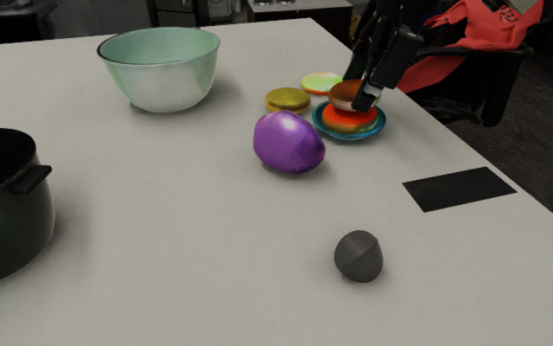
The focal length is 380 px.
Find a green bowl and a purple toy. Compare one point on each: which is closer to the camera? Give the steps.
Green bowl: at (161, 66), depth ≈ 46.0 cm
Purple toy: at (303, 151), depth ≈ 38.4 cm
Compare the depths: 38.4 < 46.0
Answer: purple toy
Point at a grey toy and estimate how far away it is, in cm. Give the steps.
Position in the image: (364, 255)
Edge pixels: (342, 238), (379, 275)
Apparent size = sqrt((379 - 342)^2 + (275 - 238)^2) = 52 px
Physical size ≈ 4.3 cm
Distance from the camera = focal length * physical size / apparent size = 380 * 4.3 / 52 = 31.4 cm
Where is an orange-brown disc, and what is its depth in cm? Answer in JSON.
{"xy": [340, 99], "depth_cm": 45.7}
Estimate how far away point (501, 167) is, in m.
1.746
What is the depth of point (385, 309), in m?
0.286
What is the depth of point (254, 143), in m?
0.416
